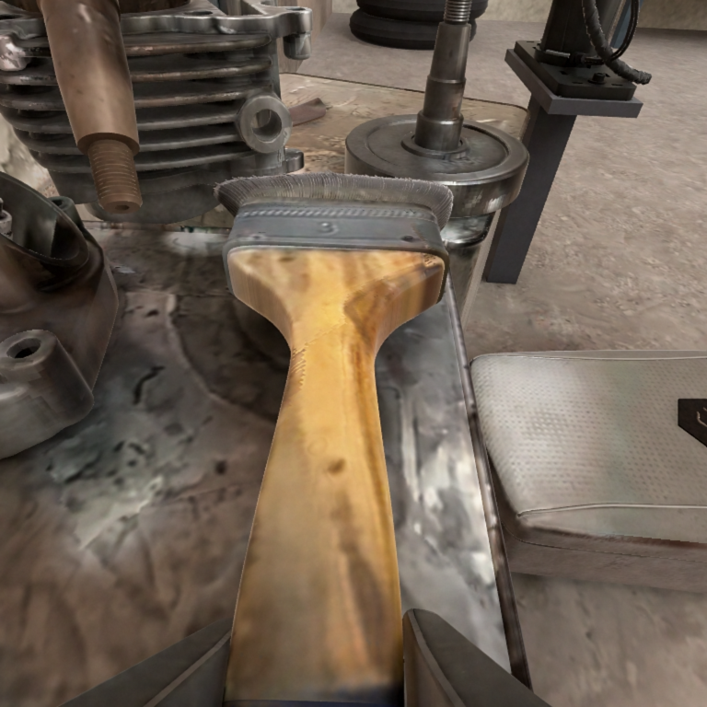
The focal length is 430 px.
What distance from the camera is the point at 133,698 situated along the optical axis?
0.04 metres

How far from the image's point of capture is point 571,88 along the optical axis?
0.38 metres

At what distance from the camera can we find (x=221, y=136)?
176 millimetres

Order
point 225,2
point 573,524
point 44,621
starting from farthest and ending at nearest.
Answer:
point 573,524 → point 225,2 → point 44,621

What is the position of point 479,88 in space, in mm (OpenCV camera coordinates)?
(391, -823, 1347)

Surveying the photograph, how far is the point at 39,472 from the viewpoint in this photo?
0.12m

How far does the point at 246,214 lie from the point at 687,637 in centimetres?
42.2

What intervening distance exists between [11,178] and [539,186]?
1.740 ft

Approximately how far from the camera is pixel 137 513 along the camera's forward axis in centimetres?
11.1

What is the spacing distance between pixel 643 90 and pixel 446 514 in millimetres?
1799

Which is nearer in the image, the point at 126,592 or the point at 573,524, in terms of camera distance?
the point at 126,592

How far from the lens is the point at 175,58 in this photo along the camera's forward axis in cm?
16.6

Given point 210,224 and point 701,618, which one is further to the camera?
point 701,618

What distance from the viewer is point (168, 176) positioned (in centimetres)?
19.4

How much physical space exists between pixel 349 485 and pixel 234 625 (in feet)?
0.08

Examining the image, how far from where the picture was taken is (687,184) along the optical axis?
890 mm

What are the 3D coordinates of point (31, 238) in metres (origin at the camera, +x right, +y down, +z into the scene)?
(-0.116, -0.041, 0.157)
